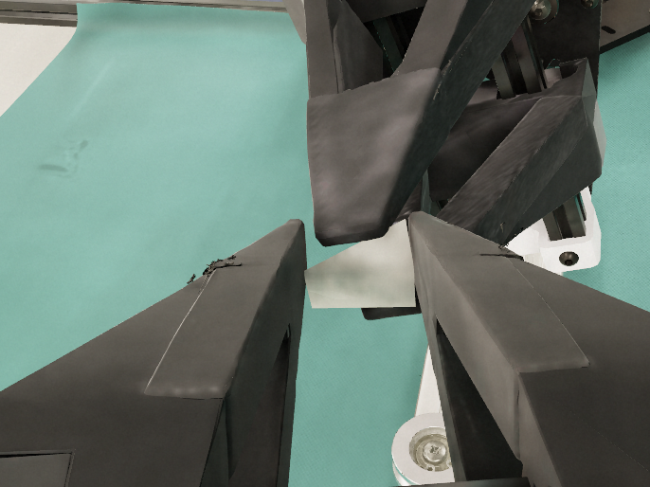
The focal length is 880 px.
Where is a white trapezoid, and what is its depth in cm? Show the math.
Position in the image: (354, 273)
Endpoints: (310, 268), (413, 262)
Span in pixels = sqrt((413 - 310)**2 + (268 - 262)**2) = 103 px
Actual span ~ 1.8 cm
Depth = focal length * actual span / span in pixels = 880 * 1.8 / 103 = 15.4 cm
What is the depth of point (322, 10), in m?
0.18
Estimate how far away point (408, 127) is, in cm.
15.7
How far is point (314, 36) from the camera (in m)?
0.18
